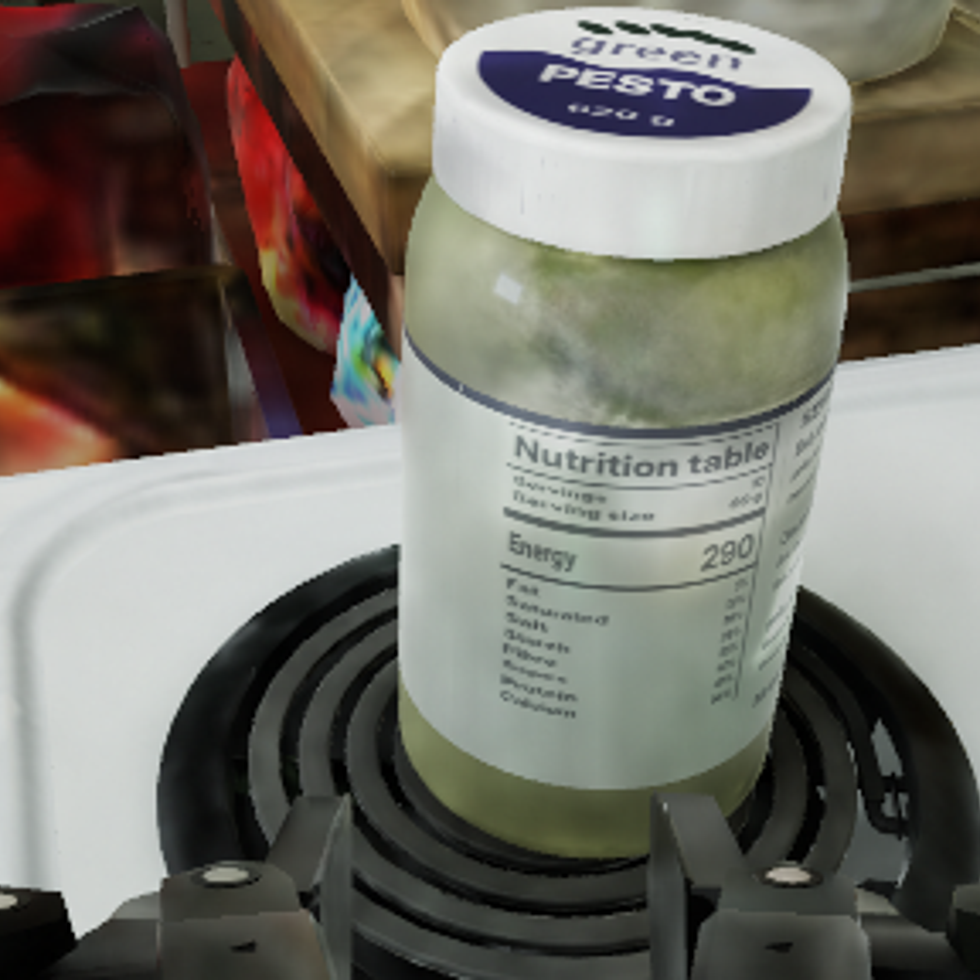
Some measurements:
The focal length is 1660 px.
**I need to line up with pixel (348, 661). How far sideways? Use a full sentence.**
Seen from the wrist camera, pixel (348, 661) is offset from the fingertips by 3.6 cm to the left.

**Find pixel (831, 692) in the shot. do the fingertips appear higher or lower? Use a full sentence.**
The fingertips are lower in the shot.

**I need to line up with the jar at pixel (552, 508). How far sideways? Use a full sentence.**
Seen from the wrist camera, the jar at pixel (552, 508) is offset from the fingertips by 1.0 cm to the right.

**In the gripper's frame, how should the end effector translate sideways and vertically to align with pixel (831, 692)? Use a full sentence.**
To center pixel (831, 692) on the tool axis, the gripper moves 8.2 cm to the right and 1.7 cm down.

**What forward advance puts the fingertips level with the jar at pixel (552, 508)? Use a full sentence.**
The gripper's remaining advance to be level with the jar at pixel (552, 508) is 12.0 cm.

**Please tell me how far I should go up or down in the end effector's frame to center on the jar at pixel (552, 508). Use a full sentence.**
The TCP, moving up or down in the gripper's frame to center on the jar at pixel (552, 508), needs to go 3.4 cm up.

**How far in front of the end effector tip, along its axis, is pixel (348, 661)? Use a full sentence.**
The along-axis distance from the fingertips to pixel (348, 661) works out to 22.3 cm.

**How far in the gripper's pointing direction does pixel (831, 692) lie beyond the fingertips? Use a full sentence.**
Projected onto the approach axis, the distance from the fingertips to pixel (831, 692) comes to 21.9 cm.

